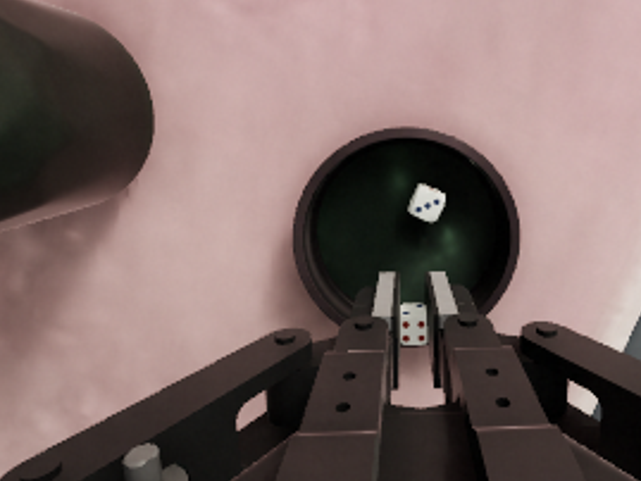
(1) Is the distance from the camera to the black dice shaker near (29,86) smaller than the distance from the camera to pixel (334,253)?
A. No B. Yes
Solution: B
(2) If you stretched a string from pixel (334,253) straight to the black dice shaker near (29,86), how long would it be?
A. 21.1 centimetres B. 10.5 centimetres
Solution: B
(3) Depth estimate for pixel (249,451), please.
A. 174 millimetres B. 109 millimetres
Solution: B
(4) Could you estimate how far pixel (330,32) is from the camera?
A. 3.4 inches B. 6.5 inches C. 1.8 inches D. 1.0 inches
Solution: B
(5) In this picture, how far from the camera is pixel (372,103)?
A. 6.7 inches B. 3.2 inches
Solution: A
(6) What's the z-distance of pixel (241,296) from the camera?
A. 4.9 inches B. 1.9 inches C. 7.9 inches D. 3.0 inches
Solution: C
